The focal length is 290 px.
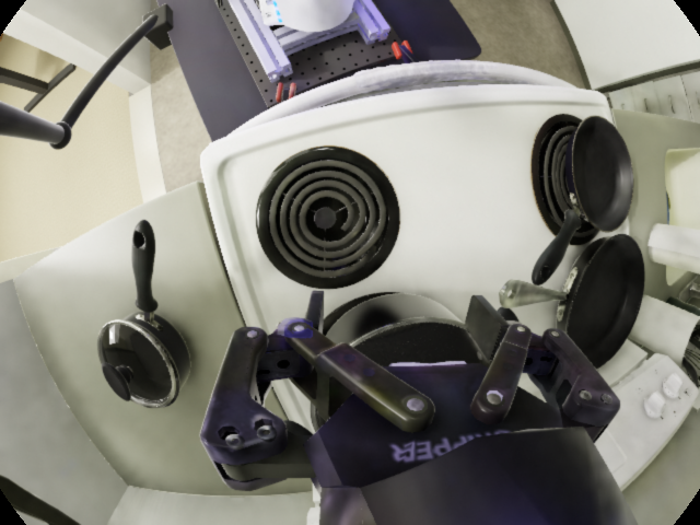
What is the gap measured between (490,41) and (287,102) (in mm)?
1510

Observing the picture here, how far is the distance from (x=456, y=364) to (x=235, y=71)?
2.012 ft

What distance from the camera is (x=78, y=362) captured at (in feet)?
1.246

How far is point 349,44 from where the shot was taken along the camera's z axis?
1.486ft

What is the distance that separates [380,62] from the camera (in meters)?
0.477

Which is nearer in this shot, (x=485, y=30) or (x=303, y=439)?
(x=303, y=439)

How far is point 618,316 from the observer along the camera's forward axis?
42.6cm

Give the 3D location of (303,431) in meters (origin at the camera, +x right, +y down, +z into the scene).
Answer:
(-0.057, 0.208, 0.308)

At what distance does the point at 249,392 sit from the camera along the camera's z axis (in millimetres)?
78

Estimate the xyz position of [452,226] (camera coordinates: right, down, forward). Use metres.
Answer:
(0.144, -0.050, 0.384)

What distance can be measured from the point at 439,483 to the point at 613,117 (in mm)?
705

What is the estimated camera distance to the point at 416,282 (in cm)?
39.6

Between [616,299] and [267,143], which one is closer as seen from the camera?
[267,143]

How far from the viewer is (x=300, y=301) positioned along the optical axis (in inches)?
15.35

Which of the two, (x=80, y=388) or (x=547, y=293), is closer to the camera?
(x=547, y=293)

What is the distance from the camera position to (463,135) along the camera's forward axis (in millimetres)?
358

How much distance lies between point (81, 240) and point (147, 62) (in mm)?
1358
